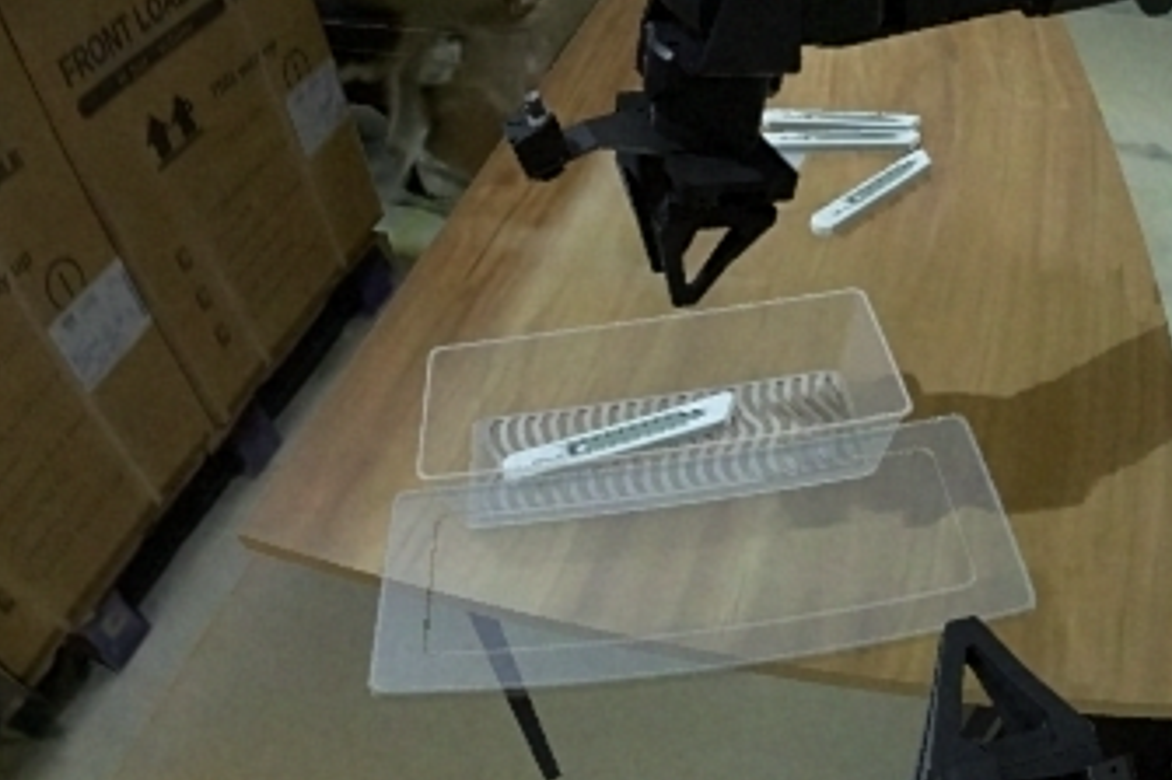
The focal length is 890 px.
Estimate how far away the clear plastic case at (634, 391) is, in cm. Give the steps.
Actual size ~ 29.3 cm
Edges: (423, 422), (891, 355)
Apparent size = sqrt((891 - 423)**2 + (422 - 355)**2) = 473 px
Depth = focal length * actual size / apparent size = 890 * 29.3 / 473 = 55.1 cm
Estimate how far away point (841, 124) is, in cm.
77.8
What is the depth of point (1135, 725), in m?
0.671
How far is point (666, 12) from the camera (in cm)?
43.4
